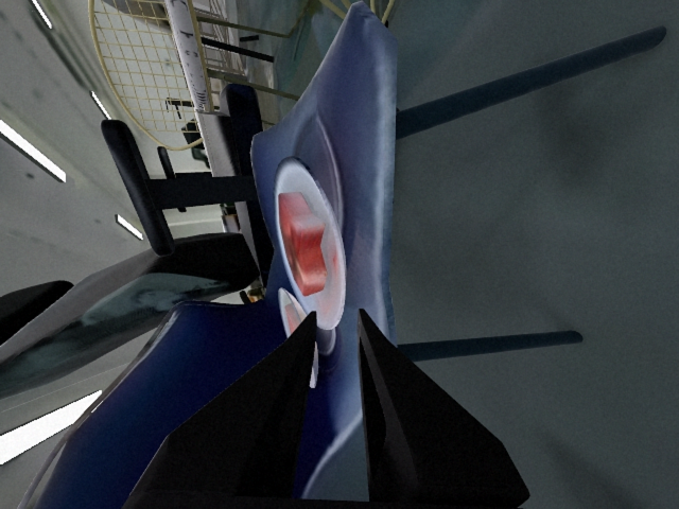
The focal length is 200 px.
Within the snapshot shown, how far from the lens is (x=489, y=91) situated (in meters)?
0.185

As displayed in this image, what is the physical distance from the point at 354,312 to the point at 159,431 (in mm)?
383

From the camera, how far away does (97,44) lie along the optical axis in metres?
0.705

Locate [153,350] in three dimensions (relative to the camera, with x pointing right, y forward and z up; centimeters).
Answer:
(-40.6, 42.9, -21.0)

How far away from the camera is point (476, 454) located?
3.6cm

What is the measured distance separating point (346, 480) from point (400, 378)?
214 mm

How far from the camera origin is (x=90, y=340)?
1.297 feet

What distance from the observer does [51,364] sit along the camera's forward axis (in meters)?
0.379

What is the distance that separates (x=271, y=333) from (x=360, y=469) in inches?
12.11

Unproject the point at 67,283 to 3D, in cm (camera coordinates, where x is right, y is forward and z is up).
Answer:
(-91.9, 66.4, -9.9)

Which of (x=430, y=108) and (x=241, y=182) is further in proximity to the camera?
(x=241, y=182)

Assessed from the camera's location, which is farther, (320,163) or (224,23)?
(224,23)

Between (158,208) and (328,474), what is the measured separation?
1.606 ft

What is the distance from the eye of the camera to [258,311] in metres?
0.473

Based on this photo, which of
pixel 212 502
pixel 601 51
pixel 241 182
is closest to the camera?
pixel 212 502

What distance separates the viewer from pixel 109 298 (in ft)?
1.353

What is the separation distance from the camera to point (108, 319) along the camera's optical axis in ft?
1.304

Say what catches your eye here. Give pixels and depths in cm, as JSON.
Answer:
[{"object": "red chunk", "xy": [293, 229], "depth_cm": 15.7}, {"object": "wire chair", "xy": [89, 5], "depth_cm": 65.7}, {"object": "black office chair", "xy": [55, 346], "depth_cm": 37.0}]
